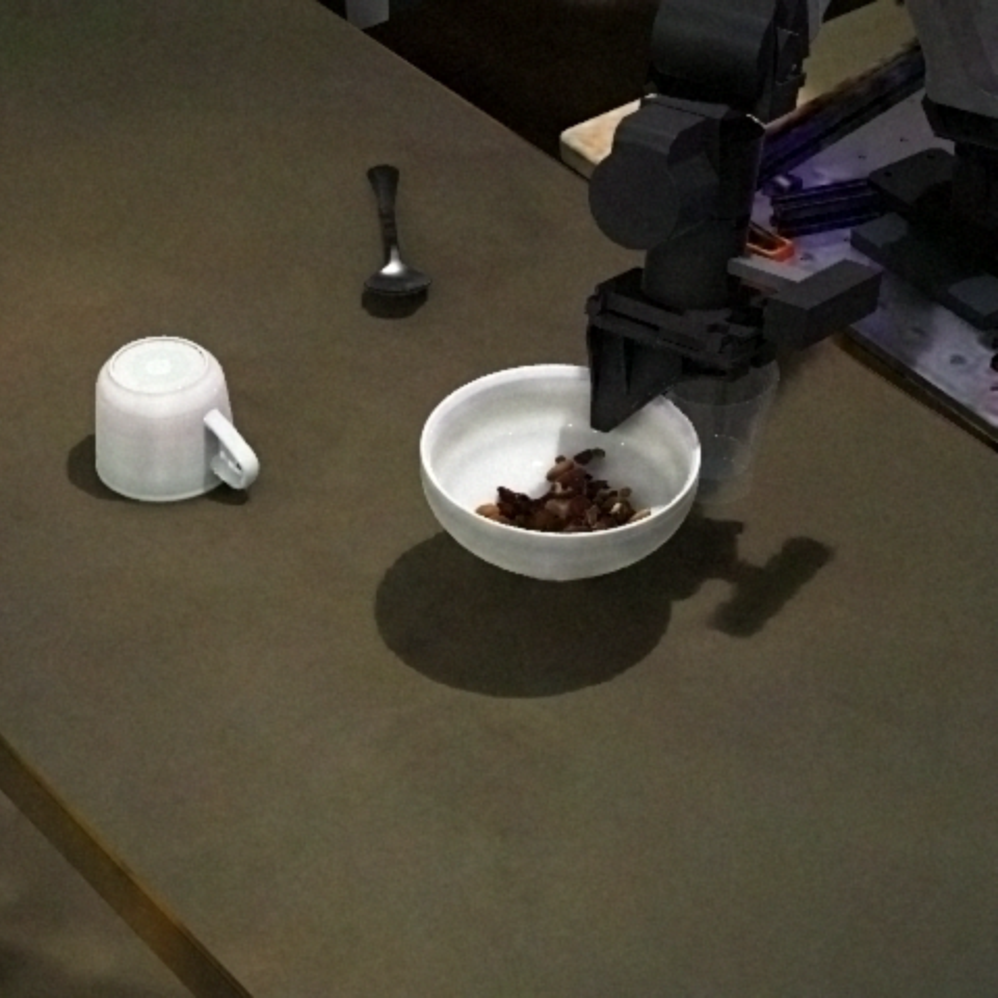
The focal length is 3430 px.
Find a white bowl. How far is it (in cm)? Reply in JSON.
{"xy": [479, 418], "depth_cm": 205.0}
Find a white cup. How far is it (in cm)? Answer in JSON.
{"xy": [148, 458], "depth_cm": 212.5}
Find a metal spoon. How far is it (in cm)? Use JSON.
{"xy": [394, 279], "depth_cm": 233.3}
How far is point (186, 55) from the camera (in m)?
2.604
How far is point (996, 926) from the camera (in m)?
1.807
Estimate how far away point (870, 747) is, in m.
1.927
